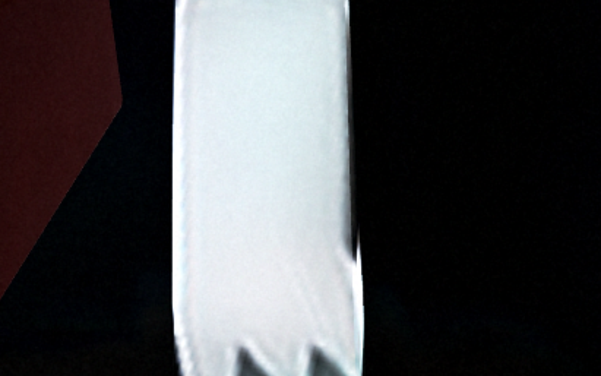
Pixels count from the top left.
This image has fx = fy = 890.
Question: Give me the depth of point <344, 362>. Answer in centimetres.
Answer: 15.3 cm

Question: Give me the depth of the white adapter seen at <261, 234>. Answer in centimetres.
Answer: 15.4 cm

Question: Give me the depth of point <187, 240>. Answer in centimetres.
Answer: 15.5 cm

Question: Give me the depth of point <398, 177>. Answer in centimetres.
Answer: 17.3 cm

Question: Give me the depth of point <530, 353>. Answer in centimetres.
Answer: 16.5 cm

